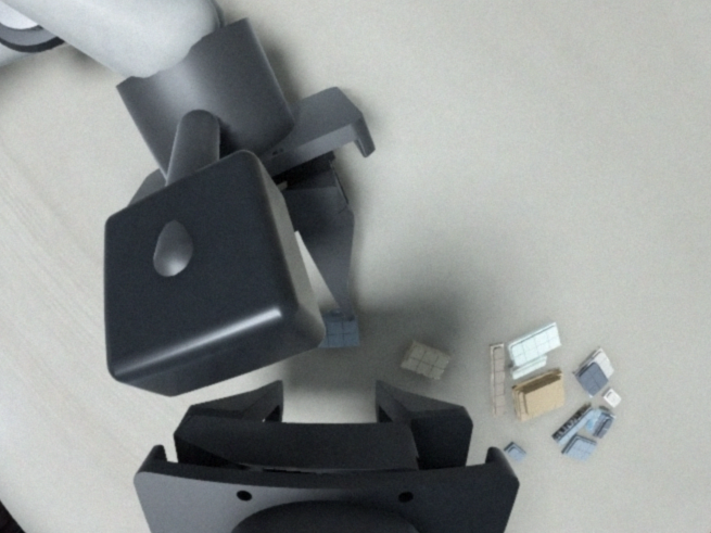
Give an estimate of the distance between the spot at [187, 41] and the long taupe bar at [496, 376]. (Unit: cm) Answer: Best guess: 22.1cm.
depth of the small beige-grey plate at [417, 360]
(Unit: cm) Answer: Around 22.3cm.
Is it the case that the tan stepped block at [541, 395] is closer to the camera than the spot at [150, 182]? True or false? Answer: false
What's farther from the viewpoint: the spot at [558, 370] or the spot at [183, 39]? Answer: The spot at [558, 370] lies farther out.
